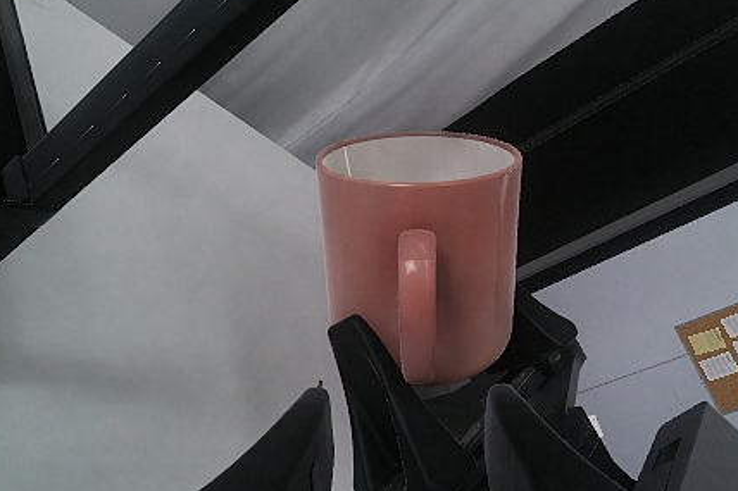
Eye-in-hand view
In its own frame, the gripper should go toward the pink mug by 8 mm left and 23 mm up.
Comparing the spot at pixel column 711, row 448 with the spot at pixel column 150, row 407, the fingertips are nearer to the spot at pixel column 711, row 448.
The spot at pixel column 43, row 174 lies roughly 173 mm from the fingertips.
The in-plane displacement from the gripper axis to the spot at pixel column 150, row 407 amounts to 207 mm left and 152 mm down.
